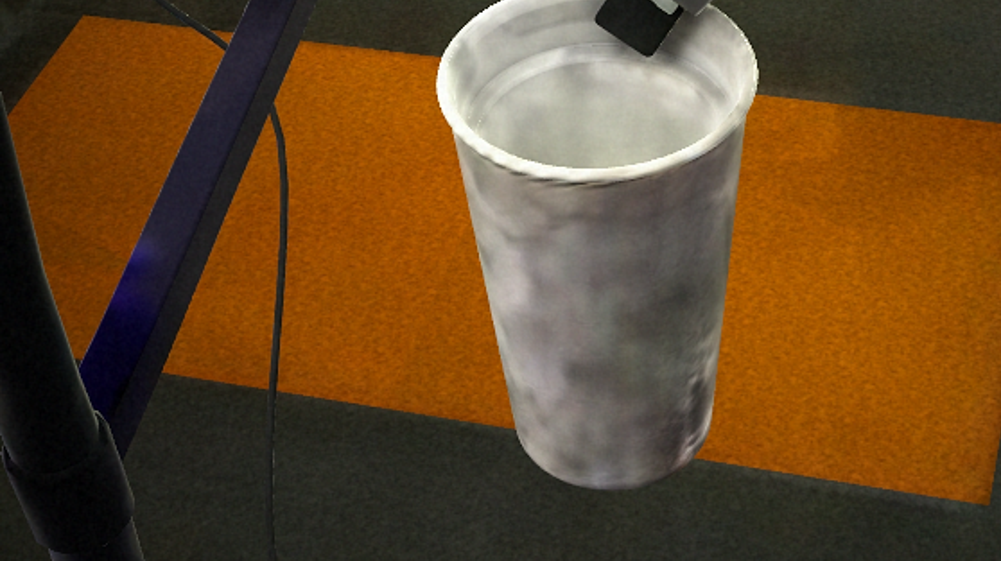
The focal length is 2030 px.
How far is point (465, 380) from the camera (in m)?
2.135
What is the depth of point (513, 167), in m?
0.550
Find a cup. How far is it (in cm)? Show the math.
Location: (609, 187)
Edge pixels: (470, 216), (730, 251)
Size in the image = sqrt((730 - 470)**2 + (251 - 216)**2) = 262 px
Physical size ~ 7.7 cm
Distance = focal length * physical size / size in the image = 2030 * 7.7 / 262 = 59.7 cm
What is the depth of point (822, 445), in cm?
204.2
